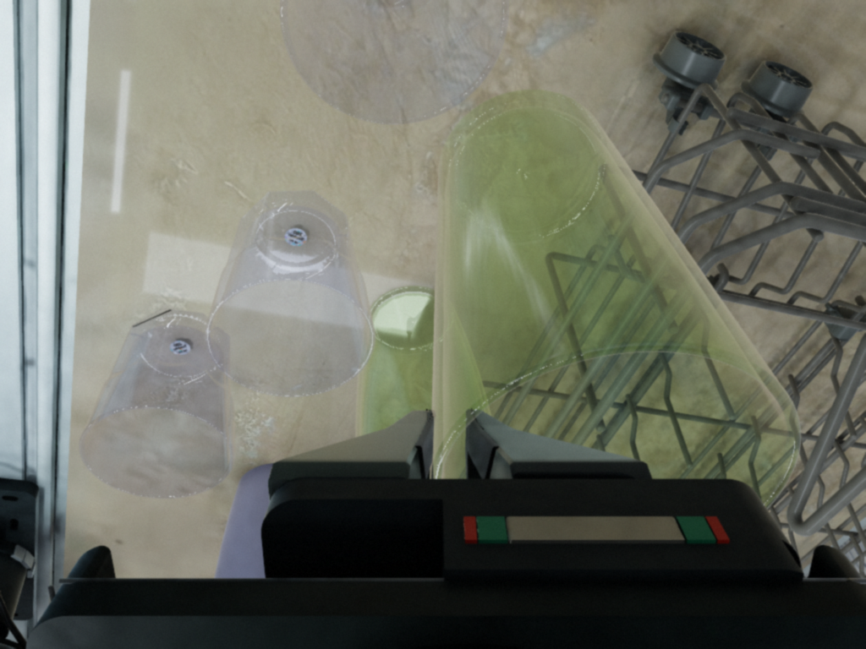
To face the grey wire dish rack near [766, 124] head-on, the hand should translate 141 millimetres to the right and 51 millimetres up.
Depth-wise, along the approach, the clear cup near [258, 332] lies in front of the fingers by 226 millimetres.
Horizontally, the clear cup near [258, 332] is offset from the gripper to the left.
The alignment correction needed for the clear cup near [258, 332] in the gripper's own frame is 100 millimetres to the left and 67 millimetres down.
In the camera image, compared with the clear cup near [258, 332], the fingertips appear lower.
